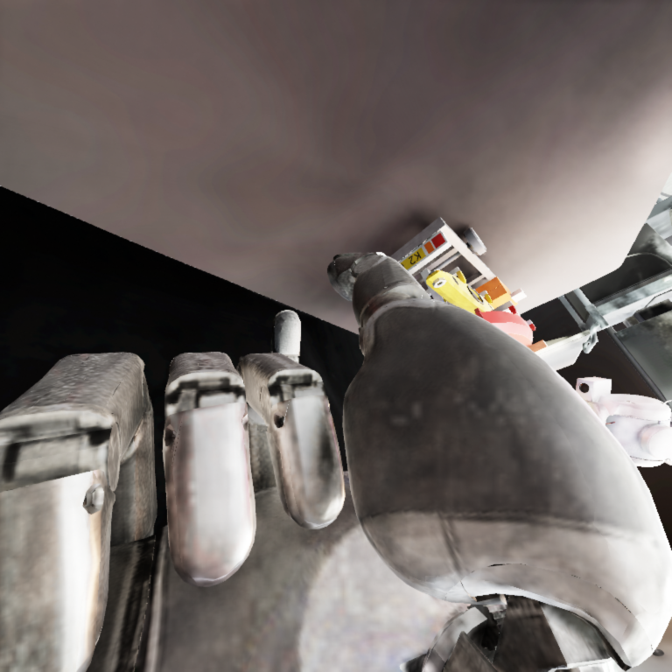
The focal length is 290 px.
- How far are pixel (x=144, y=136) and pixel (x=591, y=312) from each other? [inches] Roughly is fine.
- 68 in.
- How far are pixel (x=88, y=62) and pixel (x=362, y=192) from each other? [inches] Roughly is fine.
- 10 in.
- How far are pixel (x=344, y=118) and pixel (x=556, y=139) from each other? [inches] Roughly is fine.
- 11 in.
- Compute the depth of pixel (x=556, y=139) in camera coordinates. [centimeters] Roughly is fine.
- 35 cm.
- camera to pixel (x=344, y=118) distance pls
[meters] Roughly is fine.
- 0.26 m.
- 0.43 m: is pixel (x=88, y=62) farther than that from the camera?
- Nope.
